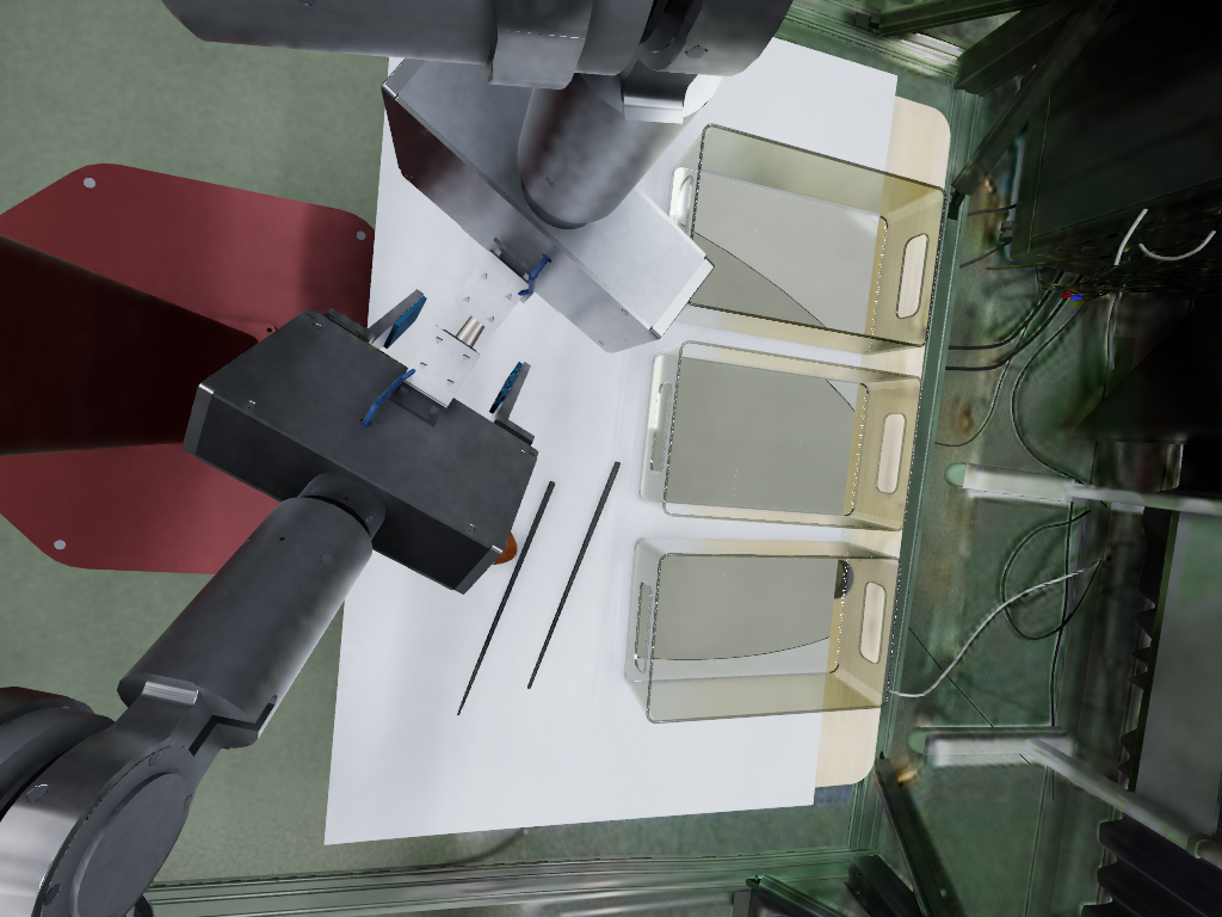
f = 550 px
object width the smoky plastic basket @ <795, 437>: 6.2 inches
the smoky plastic basket @ <795, 437> length: 10.8 inches
the black chopstick @ <541, 514> to the smoky plastic basket @ <795, 437> straight line: 11.1 inches
the smoky plastic basket @ <795, 437> camera range: 23.4 inches
